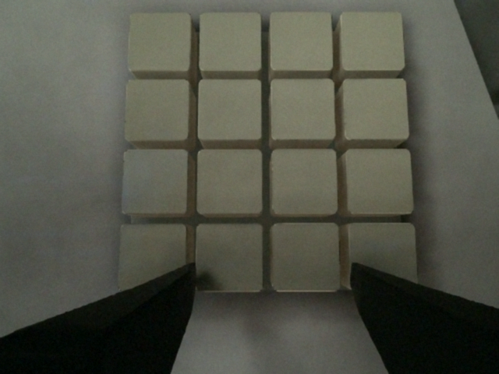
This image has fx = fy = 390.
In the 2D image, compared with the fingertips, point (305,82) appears higher.
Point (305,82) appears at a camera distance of 17 centimetres.
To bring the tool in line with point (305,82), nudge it right.
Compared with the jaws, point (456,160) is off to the right.
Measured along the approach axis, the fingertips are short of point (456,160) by 5 centimetres.
